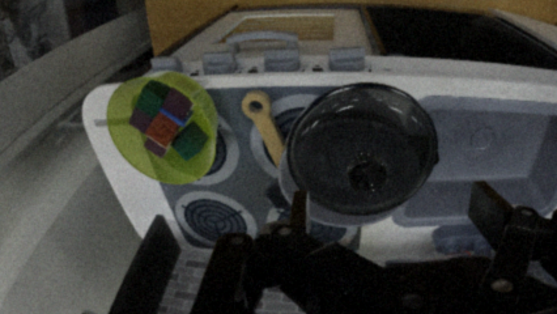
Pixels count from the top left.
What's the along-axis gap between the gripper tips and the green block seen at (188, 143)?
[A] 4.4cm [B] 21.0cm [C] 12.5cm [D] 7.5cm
[C] 12.5cm

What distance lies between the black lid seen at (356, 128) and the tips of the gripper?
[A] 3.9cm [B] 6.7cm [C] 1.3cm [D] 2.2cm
[B] 6.7cm

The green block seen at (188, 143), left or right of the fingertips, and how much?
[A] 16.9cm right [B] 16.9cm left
[B] 16.9cm left

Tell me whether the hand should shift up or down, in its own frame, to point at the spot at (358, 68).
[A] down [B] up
[B] up

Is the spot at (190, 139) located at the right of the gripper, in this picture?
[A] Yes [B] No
[B] No

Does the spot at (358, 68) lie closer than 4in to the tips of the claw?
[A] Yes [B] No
[B] No

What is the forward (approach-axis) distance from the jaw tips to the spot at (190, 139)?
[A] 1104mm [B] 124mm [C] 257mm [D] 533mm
[B] 124mm

